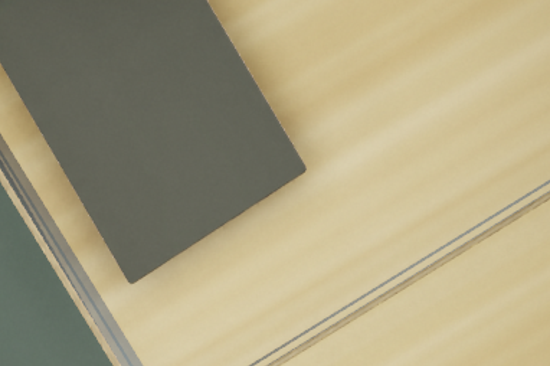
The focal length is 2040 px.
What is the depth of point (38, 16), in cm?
40.3
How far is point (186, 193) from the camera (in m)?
0.40
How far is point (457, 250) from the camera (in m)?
0.35
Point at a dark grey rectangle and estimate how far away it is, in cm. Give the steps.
Position in the image: (147, 38)
Opposite edges: (39, 128), (220, 22)
Size in the image = sqrt((220 - 39)**2 + (128 - 22)**2) = 210 px
Physical size ~ 4.1 cm
Distance = focal length * physical size / size in the image = 2040 * 4.1 / 210 = 39.8 cm
